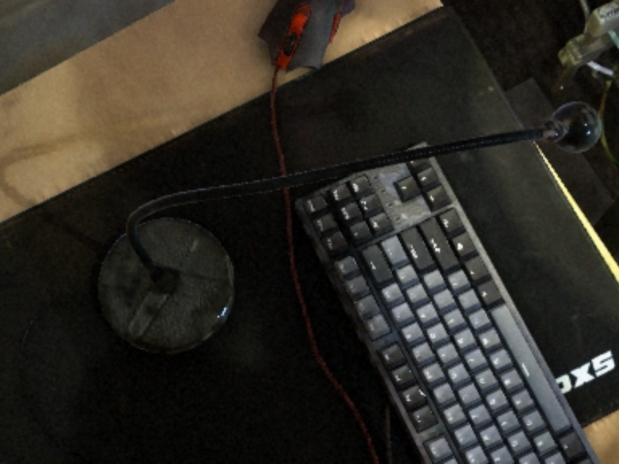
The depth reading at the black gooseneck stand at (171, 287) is 93 centimetres.
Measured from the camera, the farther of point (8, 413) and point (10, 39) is point (10, 39).
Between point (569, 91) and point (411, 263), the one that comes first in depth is point (411, 263).
